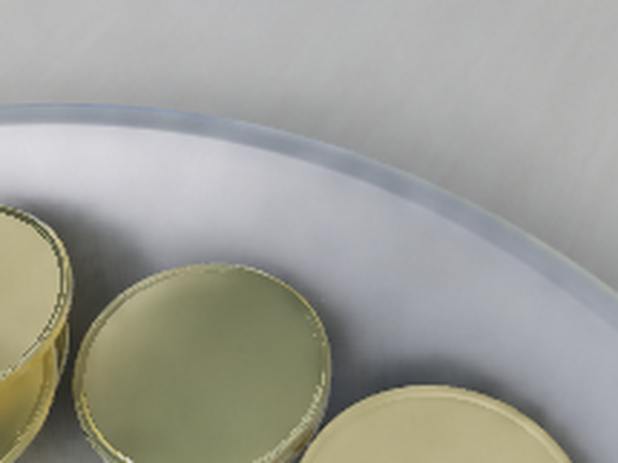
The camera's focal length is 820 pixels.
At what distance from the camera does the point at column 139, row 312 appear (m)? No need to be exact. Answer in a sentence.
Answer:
The range from the camera to the point at column 139, row 312 is 0.11 m.
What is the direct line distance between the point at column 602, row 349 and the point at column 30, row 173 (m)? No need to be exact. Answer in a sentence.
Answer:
Going straight from the point at column 602, row 349 to the point at column 30, row 173 covers 0.08 m.
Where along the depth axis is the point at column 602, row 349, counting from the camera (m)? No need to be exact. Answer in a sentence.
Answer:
The z-distance from the camera to the point at column 602, row 349 is 0.09 m.
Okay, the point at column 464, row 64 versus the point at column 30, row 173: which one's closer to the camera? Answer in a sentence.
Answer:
Between the point at column 464, row 64 and the point at column 30, row 173, the lens is nearest to the point at column 30, row 173.
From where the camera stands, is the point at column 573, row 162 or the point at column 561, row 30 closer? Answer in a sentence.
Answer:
Of the point at column 573, row 162 and the point at column 561, row 30, the one in front from the camera's view is the point at column 573, row 162.
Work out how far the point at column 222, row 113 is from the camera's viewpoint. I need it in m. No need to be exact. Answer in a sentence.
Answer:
As far as I can tell, the point at column 222, row 113 is 0.15 m from the camera.
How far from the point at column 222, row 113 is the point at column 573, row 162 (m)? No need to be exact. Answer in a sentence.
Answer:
The real-world distance between the point at column 573, row 162 and the point at column 222, row 113 is approximately 0.06 m.
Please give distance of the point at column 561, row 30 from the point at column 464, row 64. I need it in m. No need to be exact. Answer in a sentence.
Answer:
Going straight from the point at column 561, row 30 to the point at column 464, row 64 covers 0.02 m.
